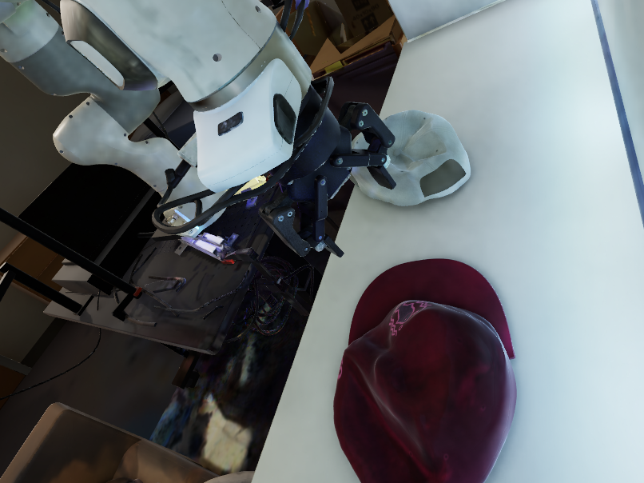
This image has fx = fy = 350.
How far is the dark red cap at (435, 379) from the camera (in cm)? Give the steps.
Real span ≈ 18.4 cm
Edges: (337, 379), (515, 379)
Apparent span = 515 − 337 = 178 px
Distance = focal length × real span ÷ apparent span = 350 × 18.4 ÷ 178 = 36.2 cm
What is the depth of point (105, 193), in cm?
121.0
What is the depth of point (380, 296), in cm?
48.6
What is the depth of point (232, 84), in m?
0.222
